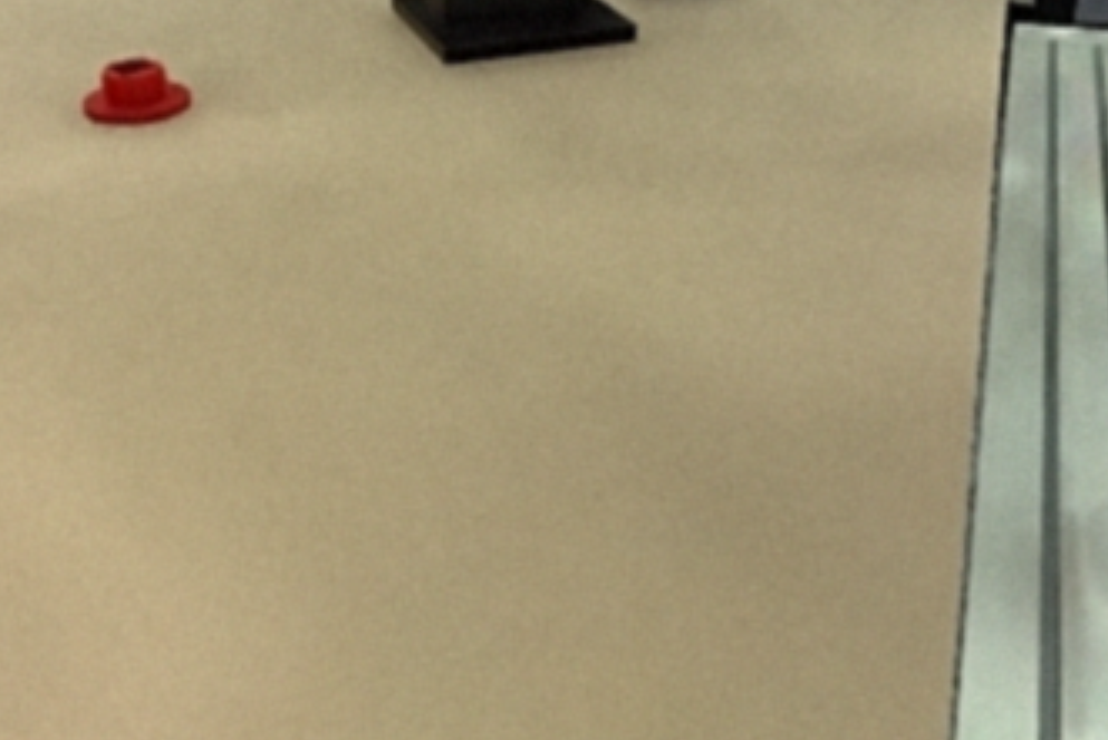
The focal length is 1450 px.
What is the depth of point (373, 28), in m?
0.635
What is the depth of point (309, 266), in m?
0.425
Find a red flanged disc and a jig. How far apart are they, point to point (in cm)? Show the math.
Red flanged disc: at (118, 105), depth ≈ 53.6 cm
Jig: at (523, 1), depth ≈ 61.6 cm
Offset in the image plane ≈ 15.9 cm
Depth offset = 61.6 - 53.6 = 8.0 cm
Distance = √(offset in the image plane² + depth offset²) = √(15.9² + 8.0²) = 17.8 cm
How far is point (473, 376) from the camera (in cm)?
36.7
